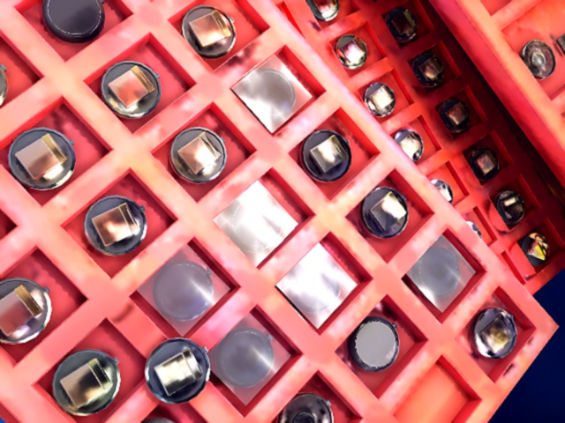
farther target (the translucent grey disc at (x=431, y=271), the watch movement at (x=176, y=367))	translucent grey disc
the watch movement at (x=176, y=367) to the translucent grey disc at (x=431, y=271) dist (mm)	225
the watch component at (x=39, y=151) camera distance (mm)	398
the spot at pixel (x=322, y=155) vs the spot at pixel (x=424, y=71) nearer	spot at pixel (x=322, y=155)
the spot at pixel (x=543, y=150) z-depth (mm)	615
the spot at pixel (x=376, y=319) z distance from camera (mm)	462
